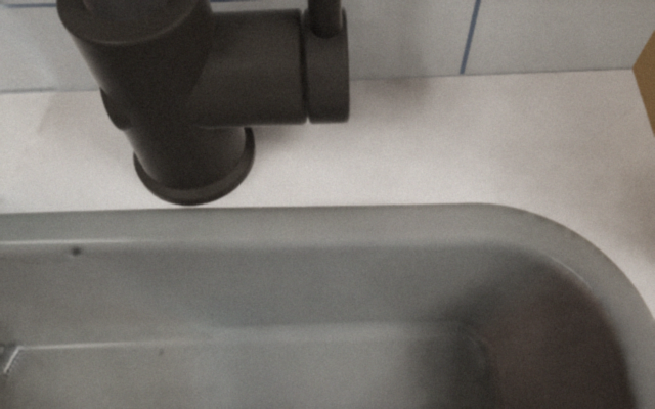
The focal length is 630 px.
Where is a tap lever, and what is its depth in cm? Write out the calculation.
Location: (322, 80)
Edges: (304, 62), (348, 61)
Span in pixels = √((348 - 304)² + (62 - 61)²) = 44 px
True span ≈ 1.0 cm
Distance from the camera = focal length · true span / span in pixels = 630 · 1.0 / 44 = 14.3 cm
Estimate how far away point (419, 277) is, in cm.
19.2
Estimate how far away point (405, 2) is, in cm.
17.6
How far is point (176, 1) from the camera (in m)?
0.133
